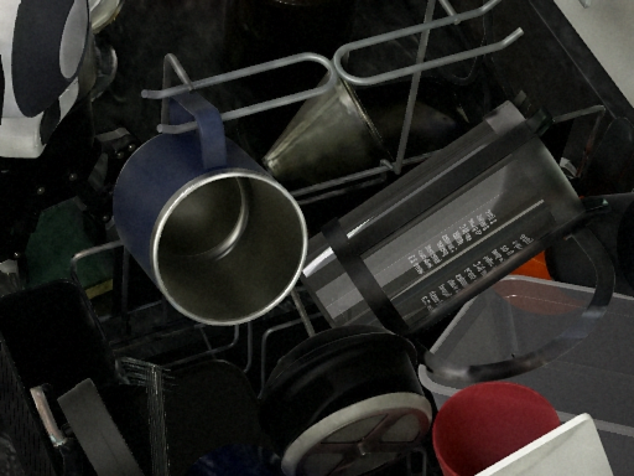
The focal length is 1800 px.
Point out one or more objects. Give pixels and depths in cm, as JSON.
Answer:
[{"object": "dark grey strip", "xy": [102, 441], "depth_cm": 101.2}, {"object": "glass carafe", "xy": [466, 234], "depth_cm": 114.5}, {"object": "blue cup", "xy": [177, 227], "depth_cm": 105.3}]

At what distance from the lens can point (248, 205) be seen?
106.7 centimetres

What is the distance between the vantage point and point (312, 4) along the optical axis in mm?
1363

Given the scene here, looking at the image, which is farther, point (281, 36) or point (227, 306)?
point (281, 36)

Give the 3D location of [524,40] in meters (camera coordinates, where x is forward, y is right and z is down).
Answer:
(1.429, 0.165, -0.157)

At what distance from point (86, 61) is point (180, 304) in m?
0.244

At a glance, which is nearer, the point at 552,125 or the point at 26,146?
the point at 26,146

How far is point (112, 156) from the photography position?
4.150 feet

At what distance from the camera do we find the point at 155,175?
39.44 inches

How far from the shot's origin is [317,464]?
1071 mm

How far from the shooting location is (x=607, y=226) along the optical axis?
3.863 feet

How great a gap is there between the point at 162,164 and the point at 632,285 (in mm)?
342

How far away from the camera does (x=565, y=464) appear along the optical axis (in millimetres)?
1025

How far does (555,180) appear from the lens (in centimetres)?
114.0

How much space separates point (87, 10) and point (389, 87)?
405mm

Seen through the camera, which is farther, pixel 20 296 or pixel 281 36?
pixel 281 36

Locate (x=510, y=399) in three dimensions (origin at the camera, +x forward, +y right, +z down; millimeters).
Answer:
(1102, 119, 99)

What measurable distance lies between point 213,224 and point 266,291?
0.069 meters
